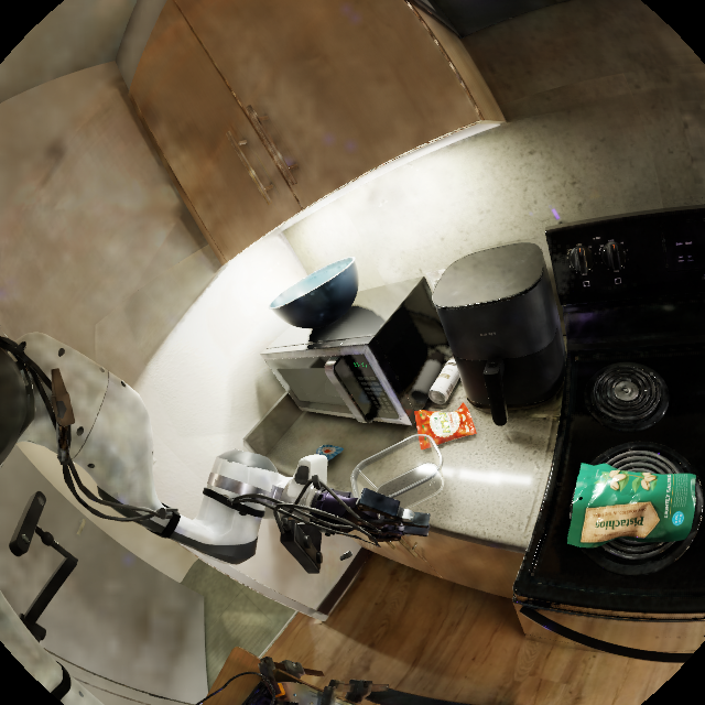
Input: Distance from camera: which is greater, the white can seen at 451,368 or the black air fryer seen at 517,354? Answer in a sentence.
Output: Comparing the black air fryer seen at 517,354 and the white can seen at 451,368, the more distant object is the white can.
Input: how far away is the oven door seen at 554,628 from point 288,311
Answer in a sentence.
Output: Point 288,311 and the oven door seen at 554,628 sit about 87.7 cm from each other.
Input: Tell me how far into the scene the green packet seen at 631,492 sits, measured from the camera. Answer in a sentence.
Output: Seen from the camera, the green packet seen at 631,492 lies at a depth of 28.3 cm.
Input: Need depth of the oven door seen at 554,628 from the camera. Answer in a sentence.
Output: The camera's distance to the oven door seen at 554,628 comes out to 26.2 cm.
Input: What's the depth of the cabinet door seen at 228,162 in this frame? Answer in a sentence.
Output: The z-distance from the camera to the cabinet door seen at 228,162 is 62.7 cm.
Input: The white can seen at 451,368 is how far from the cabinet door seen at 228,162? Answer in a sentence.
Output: A string stretched from the cabinet door seen at 228,162 to the white can seen at 451,368 would measure 78.9 cm.
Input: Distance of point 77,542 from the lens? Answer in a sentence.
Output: As far as I can tell, point 77,542 is 89.9 cm from the camera.
